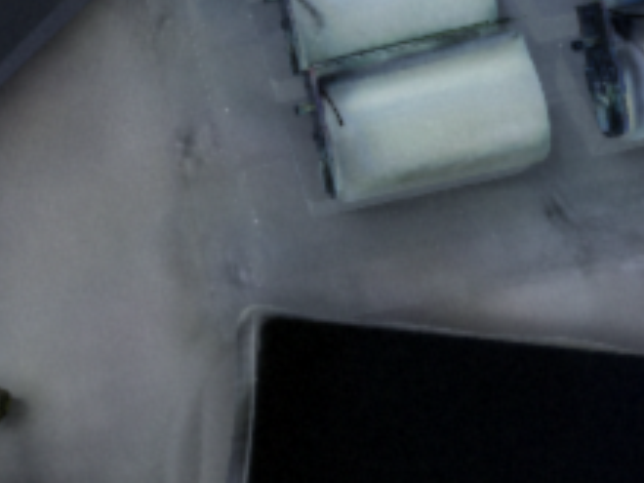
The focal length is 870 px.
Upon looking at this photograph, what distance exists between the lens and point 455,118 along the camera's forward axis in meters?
0.29

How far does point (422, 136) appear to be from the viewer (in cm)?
29.4

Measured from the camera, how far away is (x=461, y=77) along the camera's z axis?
29.8 centimetres

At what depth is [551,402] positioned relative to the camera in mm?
274

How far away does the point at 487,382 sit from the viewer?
27.4 cm

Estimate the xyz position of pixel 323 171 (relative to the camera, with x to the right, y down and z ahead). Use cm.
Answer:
(-0.1, -2.4, 29.9)

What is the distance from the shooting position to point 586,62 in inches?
12.65

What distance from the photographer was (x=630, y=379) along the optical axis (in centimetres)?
27.8

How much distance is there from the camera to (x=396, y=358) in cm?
27.4

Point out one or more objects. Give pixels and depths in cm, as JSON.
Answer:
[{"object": "black phone", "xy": [367, 425], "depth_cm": 26.7}]
